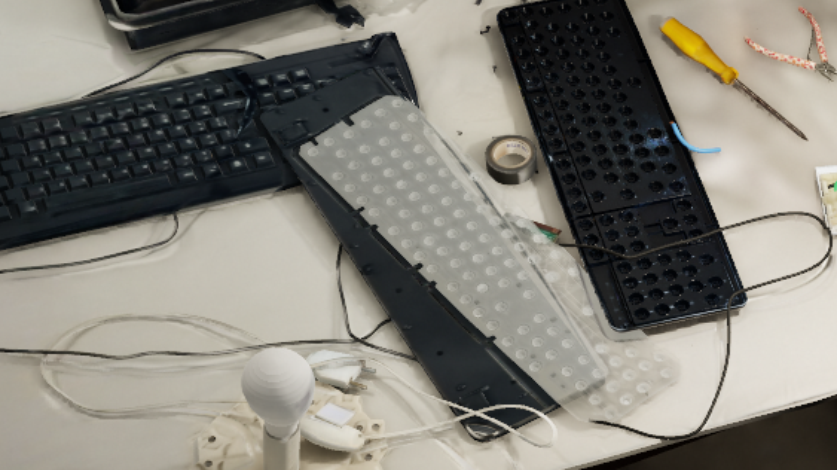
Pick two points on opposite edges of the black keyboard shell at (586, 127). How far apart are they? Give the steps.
Real size: about 13.8 cm
Edges: (539, 147), (665, 96)
Size in the image = sqrt((665 - 539)^2 + (147 - 96)^2) = 136 px
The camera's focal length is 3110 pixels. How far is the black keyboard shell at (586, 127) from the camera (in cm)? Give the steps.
Distance = focal length * real size / size in the image = 3110 * 13.8 / 136 = 315.6 cm
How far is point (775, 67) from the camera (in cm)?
304.6
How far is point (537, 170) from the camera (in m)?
2.95
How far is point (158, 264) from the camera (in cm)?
286.3
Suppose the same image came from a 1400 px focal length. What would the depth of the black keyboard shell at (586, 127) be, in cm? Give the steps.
Distance = focal length * real size / size in the image = 1400 * 13.8 / 136 = 142.1 cm
